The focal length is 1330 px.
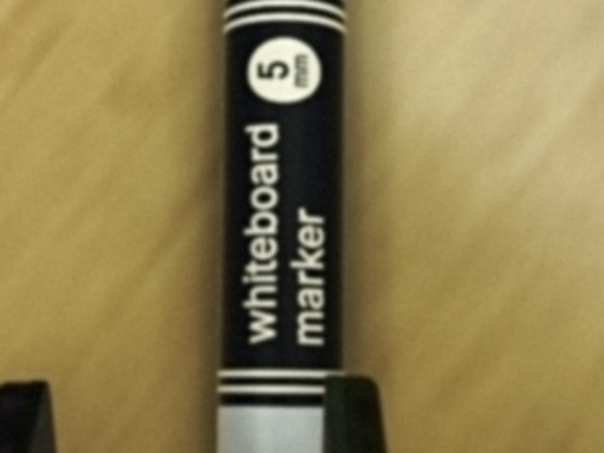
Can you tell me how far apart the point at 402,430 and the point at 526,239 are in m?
0.04

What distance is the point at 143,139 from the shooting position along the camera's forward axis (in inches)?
8.37

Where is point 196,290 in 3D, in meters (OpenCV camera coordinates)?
(-0.017, 0.010, 0.209)

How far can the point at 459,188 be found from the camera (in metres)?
0.21

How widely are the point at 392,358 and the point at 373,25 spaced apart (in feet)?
0.18

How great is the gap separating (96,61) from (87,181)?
0.02m

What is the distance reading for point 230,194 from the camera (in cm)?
19.6

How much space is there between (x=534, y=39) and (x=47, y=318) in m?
0.09

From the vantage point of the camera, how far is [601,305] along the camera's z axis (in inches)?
8.26

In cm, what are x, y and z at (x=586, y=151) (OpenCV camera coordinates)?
(4.5, -1.2, 21.3)

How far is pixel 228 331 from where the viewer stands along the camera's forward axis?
0.19 meters

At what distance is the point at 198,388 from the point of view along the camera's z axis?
0.680ft

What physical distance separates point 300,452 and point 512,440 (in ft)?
0.12

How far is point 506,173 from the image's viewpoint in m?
0.21

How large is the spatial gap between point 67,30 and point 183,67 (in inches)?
0.78

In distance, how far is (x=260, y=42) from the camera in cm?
19.6

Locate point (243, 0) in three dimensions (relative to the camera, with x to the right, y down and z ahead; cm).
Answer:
(-0.9, -3.4, 19.8)

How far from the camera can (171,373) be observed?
208 millimetres
